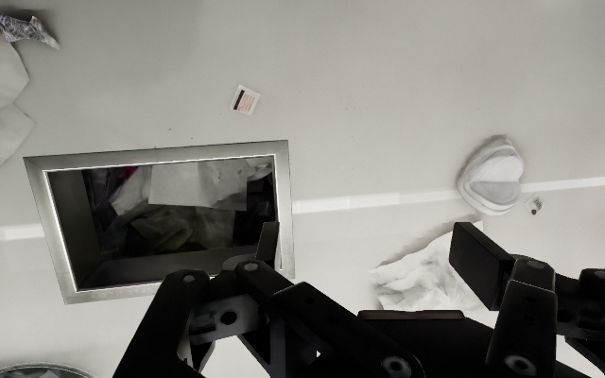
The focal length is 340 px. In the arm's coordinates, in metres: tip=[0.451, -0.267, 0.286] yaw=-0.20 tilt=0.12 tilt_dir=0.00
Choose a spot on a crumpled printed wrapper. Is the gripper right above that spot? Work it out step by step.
Crumpled printed wrapper: at (26, 30)
Going straight down, the gripper lands at: (298, 146)
Gap right in the image ≈ -0.262 m
Gap up in the image ≈ 0.118 m
Image right, in the arm's axes = (cos(yaw), sin(yaw)) = (cos(-0.20), sin(-0.20)) = (0.980, -0.199)
Image up, in the arm's axes = (-sin(yaw), cos(yaw)) = (0.199, 0.980)
Move = gap right × image right + gap up × image up = -0.262 × (0.980, -0.199) + 0.118 × (0.199, 0.980) = (-0.233, 0.168) m
Goal = tip + move = (0.451, -0.267) + (-0.233, 0.168) = (0.218, -0.099) m
Length of the move = √((-0.233)² + 0.168²) = 0.287 m
Lined up (within 0.02 m)? 0.287 ≥ 0.02, so no
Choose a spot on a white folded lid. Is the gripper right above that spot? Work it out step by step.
White folded lid: at (478, 186)
Going straight down, the gripper lands at: (298, 146)
Gap right in the image ≈ 0.232 m
Gap up in the image ≈ -0.054 m
Image right, in the arm's axes = (cos(yaw), sin(yaw)) = (cos(-0.20), sin(-0.20)) = (0.980, -0.199)
Image up, in the arm's axes = (-sin(yaw), cos(yaw)) = (0.199, 0.980)
Move = gap right × image right + gap up × image up = 0.232 × (0.980, -0.199) + (-0.054) × (0.199, 0.980) = (0.217, -0.099) m
Goal = tip + move = (0.451, -0.267) + (0.217, -0.099) = (0.668, -0.366) m
Length of the move = √(0.217² + (-0.099)²) = 0.239 m
Lined up (within 0.02 m)? 0.239 ≥ 0.02, so no
